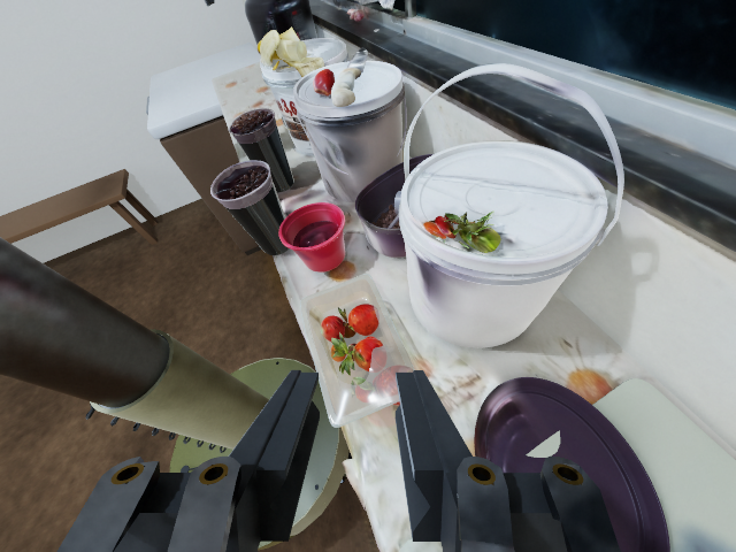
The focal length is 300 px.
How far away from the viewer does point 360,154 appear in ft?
1.688

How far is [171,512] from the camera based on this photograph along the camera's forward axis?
6.5 centimetres

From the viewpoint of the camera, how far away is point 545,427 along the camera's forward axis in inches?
12.49

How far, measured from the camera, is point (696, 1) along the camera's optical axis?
0.245 m

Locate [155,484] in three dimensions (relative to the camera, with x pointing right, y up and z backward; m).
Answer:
(-0.050, -0.049, -0.071)

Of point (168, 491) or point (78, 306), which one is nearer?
point (168, 491)

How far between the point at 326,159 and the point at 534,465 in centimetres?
51.5

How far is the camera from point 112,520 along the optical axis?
0.059 m

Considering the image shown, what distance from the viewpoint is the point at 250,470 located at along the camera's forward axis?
0.077m

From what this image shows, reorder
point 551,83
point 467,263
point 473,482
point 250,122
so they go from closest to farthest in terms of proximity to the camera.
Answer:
point 473,482
point 551,83
point 467,263
point 250,122

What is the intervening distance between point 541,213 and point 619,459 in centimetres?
24.7

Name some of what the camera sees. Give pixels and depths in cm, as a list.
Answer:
- red strawberry (327, 79): 48.2 cm
- acai cup (257, 201): 44.1 cm
- white lidded bucket (349, 171): 54.2 cm

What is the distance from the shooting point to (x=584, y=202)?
0.272 meters

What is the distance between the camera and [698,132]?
0.260 m

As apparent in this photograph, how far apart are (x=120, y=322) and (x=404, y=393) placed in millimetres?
550

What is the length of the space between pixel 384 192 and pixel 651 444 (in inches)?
18.25

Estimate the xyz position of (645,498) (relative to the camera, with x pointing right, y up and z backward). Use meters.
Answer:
(0.245, -0.196, -0.267)

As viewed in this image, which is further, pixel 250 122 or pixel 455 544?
pixel 250 122
